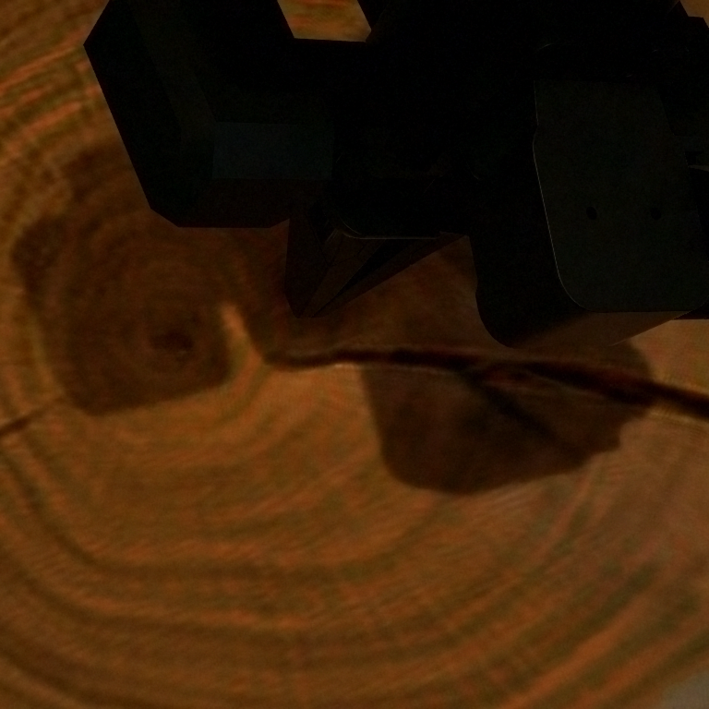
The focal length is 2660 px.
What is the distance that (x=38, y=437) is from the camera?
719mm

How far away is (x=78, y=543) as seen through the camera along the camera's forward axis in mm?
702

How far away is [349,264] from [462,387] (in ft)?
0.181

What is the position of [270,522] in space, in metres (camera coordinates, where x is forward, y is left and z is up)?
(0.707, 0.022, -0.045)

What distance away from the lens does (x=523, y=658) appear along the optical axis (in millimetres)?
690

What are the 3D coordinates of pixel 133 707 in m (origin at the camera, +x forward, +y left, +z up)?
(0.679, 0.056, -0.090)

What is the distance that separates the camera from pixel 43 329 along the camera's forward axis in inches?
29.06

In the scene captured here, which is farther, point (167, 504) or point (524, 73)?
point (167, 504)

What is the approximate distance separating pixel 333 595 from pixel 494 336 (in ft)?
0.333

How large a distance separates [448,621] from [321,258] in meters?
0.101

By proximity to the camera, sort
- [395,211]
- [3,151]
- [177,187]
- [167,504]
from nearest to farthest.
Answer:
[177,187]
[395,211]
[167,504]
[3,151]

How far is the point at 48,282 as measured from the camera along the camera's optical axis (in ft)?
2.450

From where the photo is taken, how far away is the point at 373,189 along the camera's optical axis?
65.6 cm

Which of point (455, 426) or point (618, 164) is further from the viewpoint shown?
point (455, 426)

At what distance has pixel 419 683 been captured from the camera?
0.685 m

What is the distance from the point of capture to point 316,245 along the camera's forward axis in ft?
2.311

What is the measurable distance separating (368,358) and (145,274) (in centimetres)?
6.8

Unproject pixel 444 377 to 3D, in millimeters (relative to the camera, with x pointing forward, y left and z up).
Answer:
(735, -25, -6)

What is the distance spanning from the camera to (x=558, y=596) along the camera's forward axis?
0.700 meters

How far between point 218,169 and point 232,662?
0.144 meters

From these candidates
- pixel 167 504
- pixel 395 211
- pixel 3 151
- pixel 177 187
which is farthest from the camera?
pixel 3 151

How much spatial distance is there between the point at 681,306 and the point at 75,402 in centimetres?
18.4

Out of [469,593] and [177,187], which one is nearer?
[177,187]
